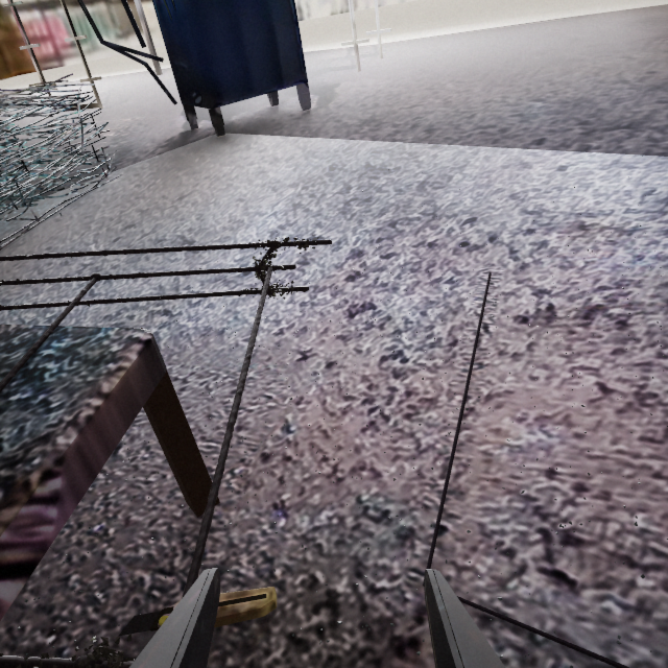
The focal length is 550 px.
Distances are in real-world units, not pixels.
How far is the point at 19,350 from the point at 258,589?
29.2cm

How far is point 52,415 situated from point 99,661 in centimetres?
20.4

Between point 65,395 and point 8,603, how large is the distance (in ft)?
0.447

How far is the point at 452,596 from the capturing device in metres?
0.100

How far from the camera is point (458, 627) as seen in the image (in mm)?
92

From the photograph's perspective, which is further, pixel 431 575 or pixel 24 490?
pixel 24 490

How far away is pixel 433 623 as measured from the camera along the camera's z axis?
10.2 centimetres

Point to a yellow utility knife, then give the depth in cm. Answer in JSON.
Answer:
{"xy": [228, 604], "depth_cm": 48.5}

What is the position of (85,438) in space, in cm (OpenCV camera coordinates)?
(-16.2, 6.8, 35.4)

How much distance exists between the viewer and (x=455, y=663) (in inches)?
3.29

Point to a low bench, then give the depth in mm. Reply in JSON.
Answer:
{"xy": [46, 397], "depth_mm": 382}

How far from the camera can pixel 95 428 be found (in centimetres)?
36.5

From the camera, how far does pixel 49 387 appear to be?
1.286 feet

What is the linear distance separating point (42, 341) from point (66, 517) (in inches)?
6.72

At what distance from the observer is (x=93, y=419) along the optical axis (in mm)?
363

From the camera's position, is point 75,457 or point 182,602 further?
point 75,457

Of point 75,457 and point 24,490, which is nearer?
point 24,490

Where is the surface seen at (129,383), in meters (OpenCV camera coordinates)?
(-0.152, 0.037, 0.405)

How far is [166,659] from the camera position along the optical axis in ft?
0.276
